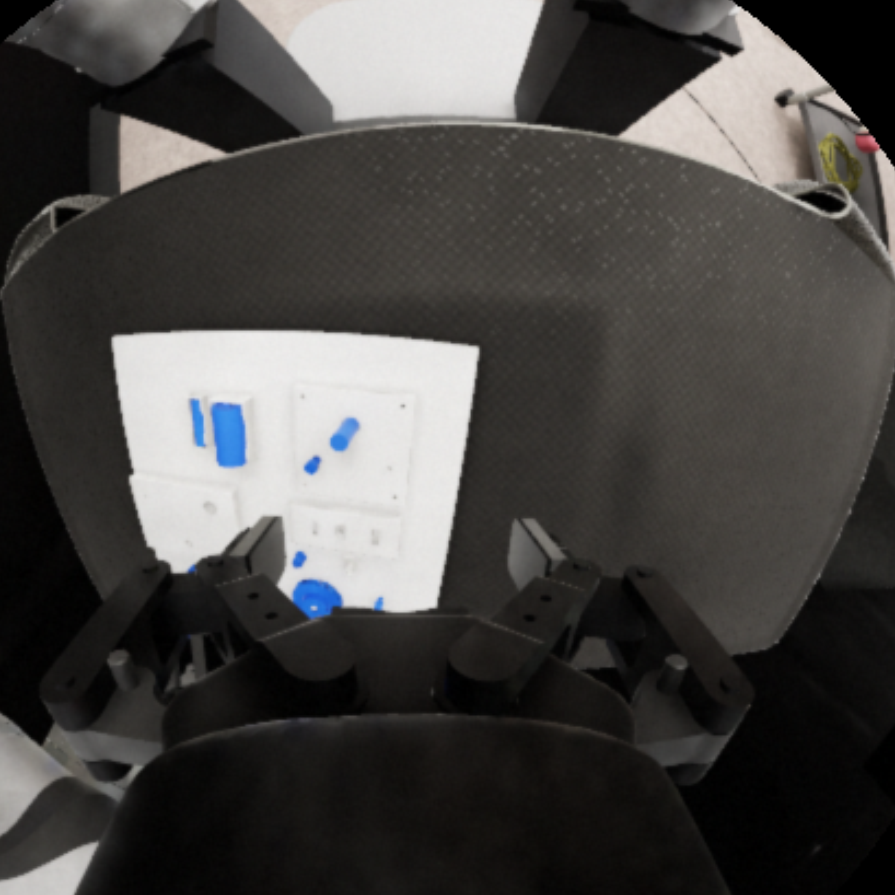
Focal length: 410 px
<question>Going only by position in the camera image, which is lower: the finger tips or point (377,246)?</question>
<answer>The finger tips</answer>
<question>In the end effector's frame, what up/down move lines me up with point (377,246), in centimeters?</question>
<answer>Up by 16.7 centimeters</answer>
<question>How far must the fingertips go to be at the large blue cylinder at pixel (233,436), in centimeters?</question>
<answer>26.2 centimeters</answer>
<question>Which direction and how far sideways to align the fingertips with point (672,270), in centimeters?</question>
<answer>Right by 23.7 centimeters</answer>
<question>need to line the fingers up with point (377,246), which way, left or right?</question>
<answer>Left</answer>
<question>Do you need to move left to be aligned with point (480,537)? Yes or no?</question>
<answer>No</answer>
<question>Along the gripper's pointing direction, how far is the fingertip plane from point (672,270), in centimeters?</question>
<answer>16.1 centimeters</answer>
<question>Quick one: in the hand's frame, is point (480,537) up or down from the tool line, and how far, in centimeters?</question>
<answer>Down by 10.6 centimeters</answer>
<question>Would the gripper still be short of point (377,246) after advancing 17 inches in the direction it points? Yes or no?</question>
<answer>No</answer>
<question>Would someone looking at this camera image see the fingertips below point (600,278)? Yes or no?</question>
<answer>Yes</answer>
